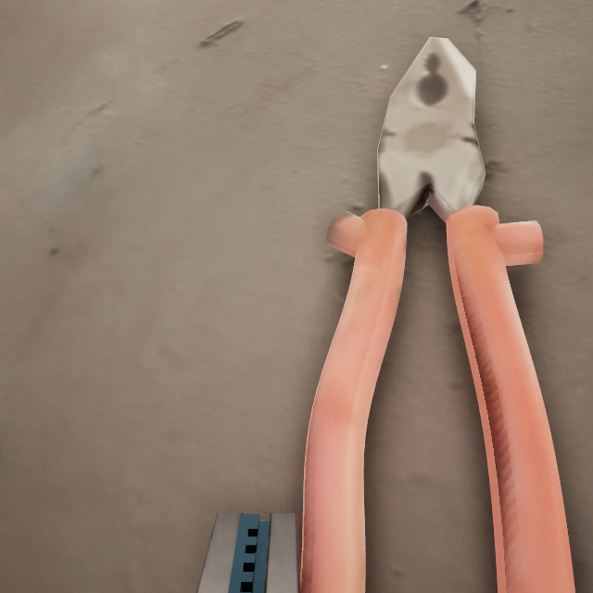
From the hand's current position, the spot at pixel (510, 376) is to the right.
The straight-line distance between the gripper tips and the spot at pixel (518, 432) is 6.3 centimeters.
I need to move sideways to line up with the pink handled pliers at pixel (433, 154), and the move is 5.2 centimeters to the right.
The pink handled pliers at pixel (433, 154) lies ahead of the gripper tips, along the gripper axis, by 7.4 centimeters.
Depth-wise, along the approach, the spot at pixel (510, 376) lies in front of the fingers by 1.7 centimeters.
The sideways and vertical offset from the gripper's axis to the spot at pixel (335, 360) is 1.8 centimeters to the right and 3.4 centimeters up.
